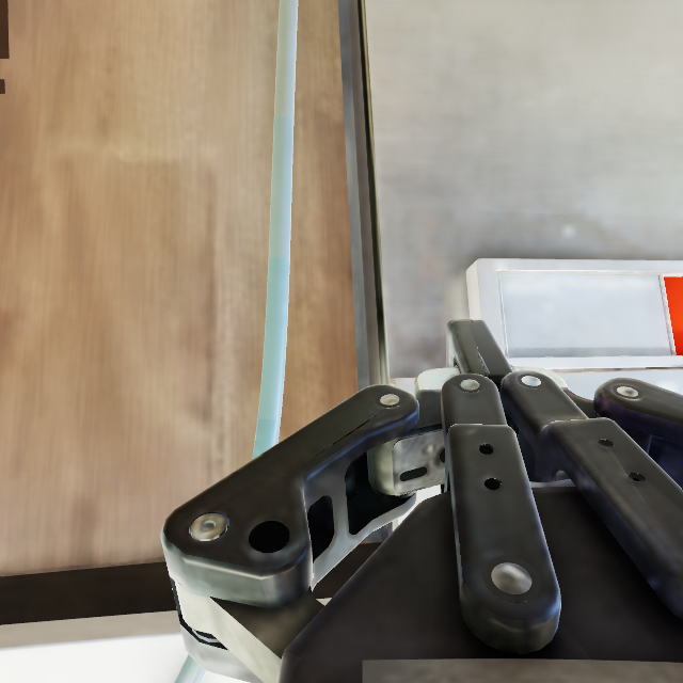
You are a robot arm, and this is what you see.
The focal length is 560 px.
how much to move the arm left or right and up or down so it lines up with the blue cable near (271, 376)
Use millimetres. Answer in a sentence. The move is 63 millimeters to the left and 29 millimeters down.
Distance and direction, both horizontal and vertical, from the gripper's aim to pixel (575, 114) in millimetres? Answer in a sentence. Move 83 millimeters to the right and 61 millimeters up.
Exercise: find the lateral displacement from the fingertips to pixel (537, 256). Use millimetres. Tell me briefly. Roughly 56 millimeters to the right for pixel (537, 256).
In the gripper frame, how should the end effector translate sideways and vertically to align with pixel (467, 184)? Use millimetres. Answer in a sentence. Aligning the claw with pixel (467, 184) in the tool frame takes 24 millimeters to the right and 30 millimeters up.
